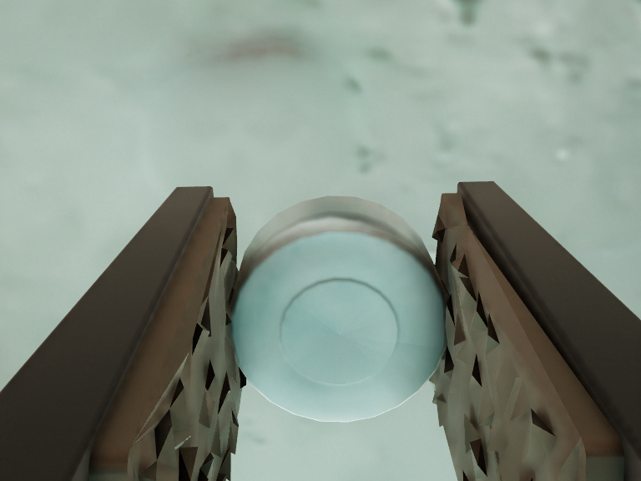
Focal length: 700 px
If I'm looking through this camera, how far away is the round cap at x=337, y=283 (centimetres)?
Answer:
around 6.9cm
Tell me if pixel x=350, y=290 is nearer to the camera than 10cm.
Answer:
yes
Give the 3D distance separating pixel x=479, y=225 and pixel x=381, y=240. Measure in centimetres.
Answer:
around 0.9cm
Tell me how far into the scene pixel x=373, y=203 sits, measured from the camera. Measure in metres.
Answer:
around 0.077m
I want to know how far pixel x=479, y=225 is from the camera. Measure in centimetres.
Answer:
around 6.7cm
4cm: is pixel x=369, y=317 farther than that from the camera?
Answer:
yes
